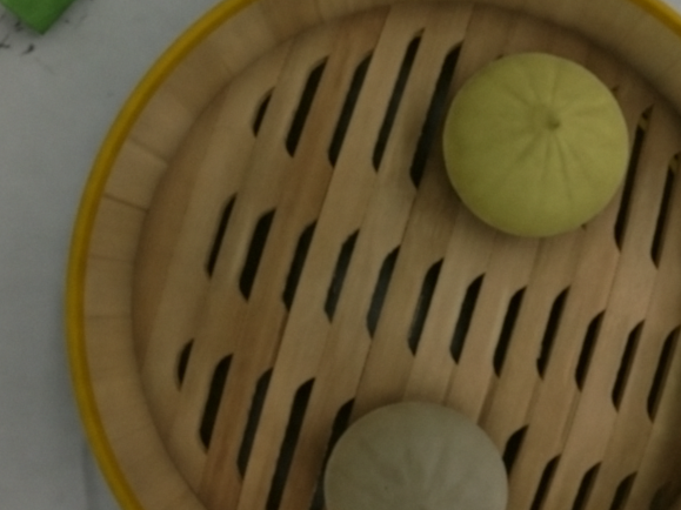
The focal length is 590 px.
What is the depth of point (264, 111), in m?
0.211
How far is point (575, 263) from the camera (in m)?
0.182
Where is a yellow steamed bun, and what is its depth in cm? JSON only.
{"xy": [545, 156], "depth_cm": 14.7}
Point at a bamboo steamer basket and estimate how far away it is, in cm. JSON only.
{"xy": [166, 236], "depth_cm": 18.1}
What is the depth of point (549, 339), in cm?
20.7
